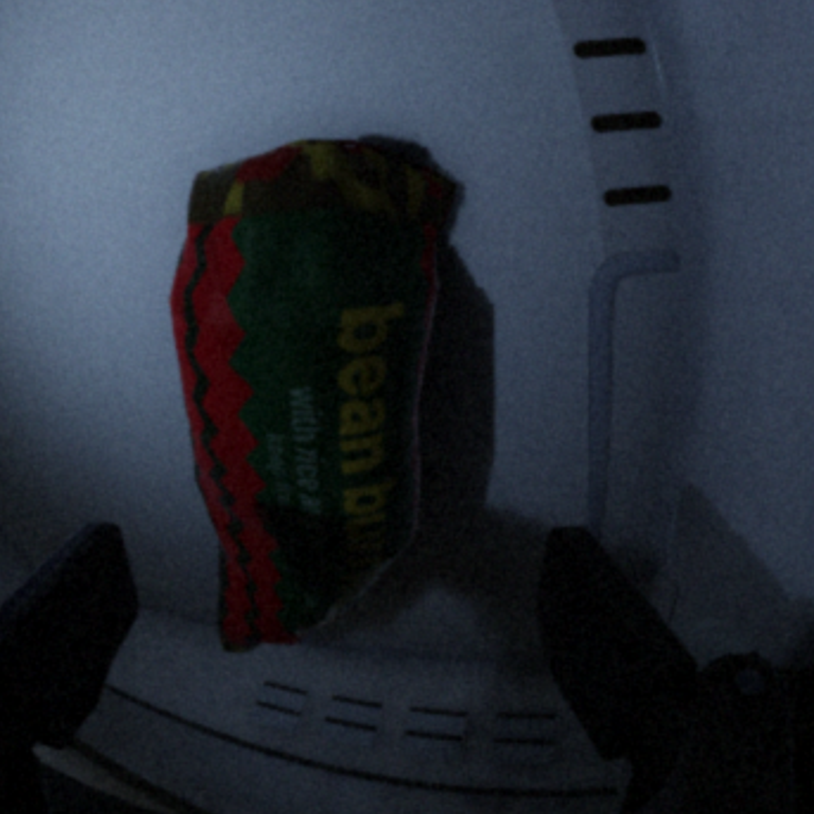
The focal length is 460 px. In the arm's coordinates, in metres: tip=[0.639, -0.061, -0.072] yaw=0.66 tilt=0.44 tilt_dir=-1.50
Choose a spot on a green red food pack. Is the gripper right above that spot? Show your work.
Green red food pack: at (352, 247)
Spot straight below the gripper: (357, 489)
Offset right in the image ~ -0.005 m
Offset up in the image ~ 0.048 m
Image right, in the arm's axes = (cos(yaw), sin(yaw)) = (cos(0.66), sin(0.66)) = (0.790, 0.613)
Image up, in the arm's axes = (-sin(yaw), cos(yaw)) = (-0.613, 0.790)
Move = offset right * image right + offset up * image up = -0.005 * (0.790, 0.613) + 0.048 * (-0.613, 0.790) = (-0.033, 0.035) m
New position = tip + move = (0.639, -0.061) + (-0.033, 0.035) = (0.606, -0.026) m
Distance to move = sqrt((-0.033)**2 + 0.035**2) = 0.048 m
Lined up (within 0.02 m)? 0.048 >= 0.02, so no
